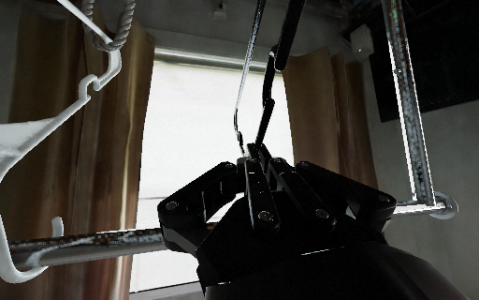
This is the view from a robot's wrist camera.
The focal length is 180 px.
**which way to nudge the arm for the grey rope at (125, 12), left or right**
Left.

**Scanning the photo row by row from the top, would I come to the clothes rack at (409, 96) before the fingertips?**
Yes.

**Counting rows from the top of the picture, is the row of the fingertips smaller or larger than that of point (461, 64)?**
Larger.

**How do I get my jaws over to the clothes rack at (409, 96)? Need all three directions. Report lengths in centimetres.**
Right 25.8 cm; up 3.5 cm; forward 10.4 cm.

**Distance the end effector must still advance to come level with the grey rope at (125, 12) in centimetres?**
16.3 cm.

